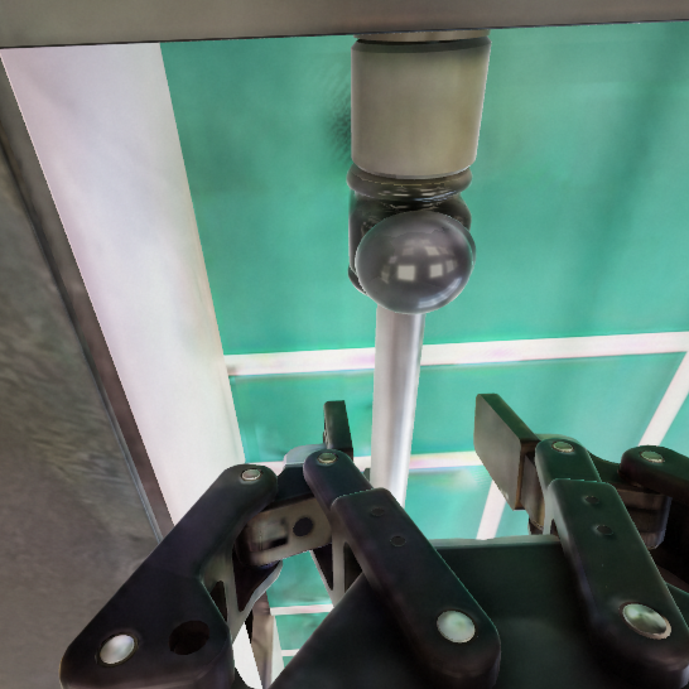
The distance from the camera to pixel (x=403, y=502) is 210 millimetres.
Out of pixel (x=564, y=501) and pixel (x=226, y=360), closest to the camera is pixel (x=564, y=501).
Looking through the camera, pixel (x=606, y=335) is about 268 millimetres away.
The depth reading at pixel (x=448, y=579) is 75 millimetres.
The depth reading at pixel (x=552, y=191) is 217 millimetres.
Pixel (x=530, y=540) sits 95 millimetres from the camera.
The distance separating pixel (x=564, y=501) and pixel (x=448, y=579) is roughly 32 millimetres.
